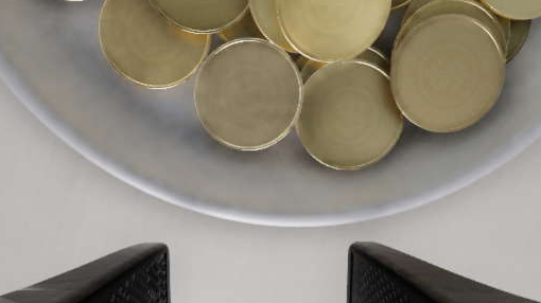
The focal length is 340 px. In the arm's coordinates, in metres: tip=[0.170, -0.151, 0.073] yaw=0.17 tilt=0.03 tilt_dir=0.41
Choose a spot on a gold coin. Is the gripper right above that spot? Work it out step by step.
Gold coin: at (441, 57)
Spot straight below the gripper: (256, 230)
Gap right in the image ≈ 0.053 m
Gap up in the image ≈ 0.056 m
Image right, in the arm's axes = (cos(yaw), sin(yaw)) = (cos(0.17), sin(0.17)) = (0.986, 0.169)
Image up, in the arm's axes = (-sin(yaw), cos(yaw)) = (-0.169, 0.986)
Move = gap right × image right + gap up × image up = 0.053 × (0.986, 0.169) + 0.056 × (-0.169, 0.986) = (0.043, 0.064) m
Goal = tip + move = (0.170, -0.151) + (0.043, 0.064) = (0.213, -0.087) m
Distance to move = √(0.043² + 0.064²) = 0.077 m
Lined up (within 0.02 m)? 0.077 ≥ 0.02, so no
